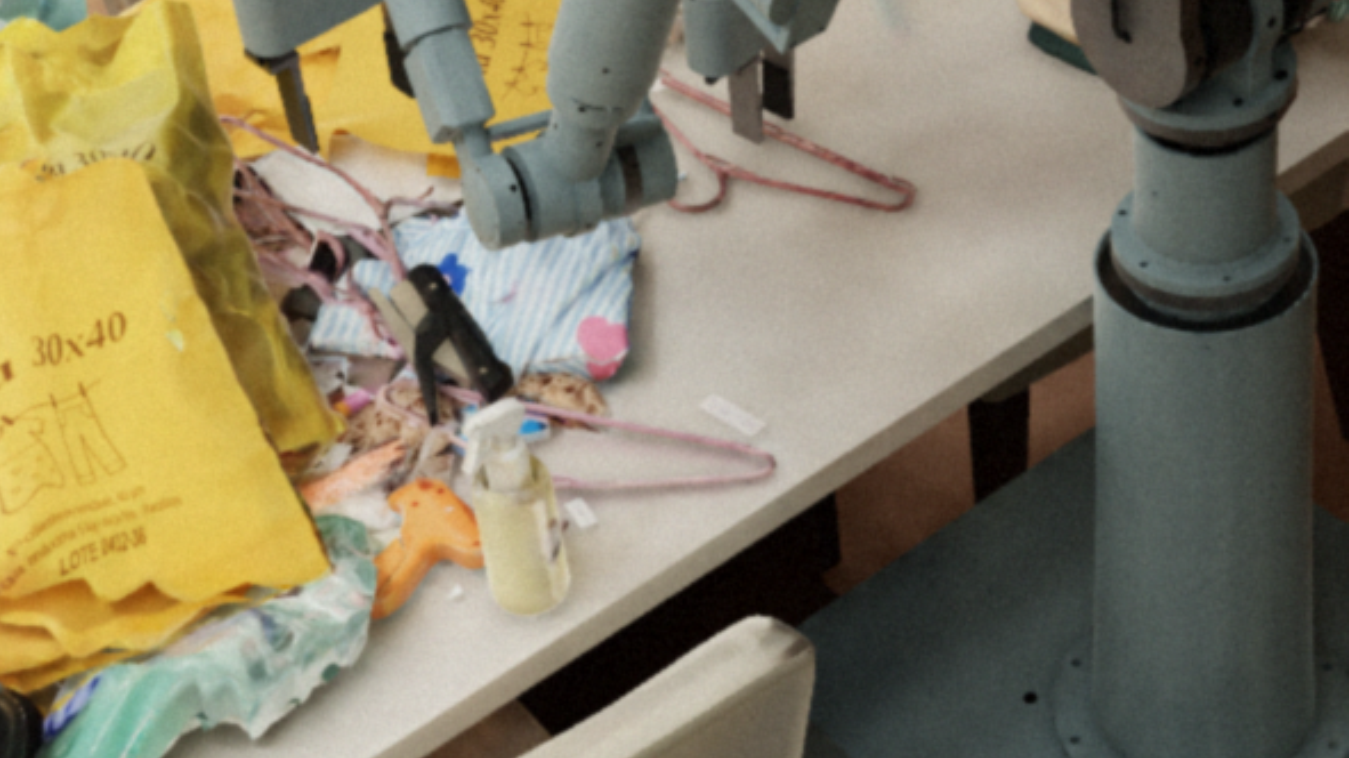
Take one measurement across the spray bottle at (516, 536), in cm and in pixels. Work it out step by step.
Physical size ≈ 5.7 cm
Edge pixels: (481, 543), (561, 528)
Apparent size = √((561 - 481)² + (543 - 528)²) = 81 px
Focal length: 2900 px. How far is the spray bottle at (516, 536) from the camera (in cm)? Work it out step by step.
Depth = focal length · physical size / apparent size = 2900 · 5.7 / 81 = 204.1 cm
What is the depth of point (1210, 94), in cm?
200.2
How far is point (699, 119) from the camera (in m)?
2.504
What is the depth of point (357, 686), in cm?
206.2
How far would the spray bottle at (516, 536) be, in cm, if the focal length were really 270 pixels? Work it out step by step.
Depth = focal length · physical size / apparent size = 270 · 5.7 / 81 = 19.0 cm
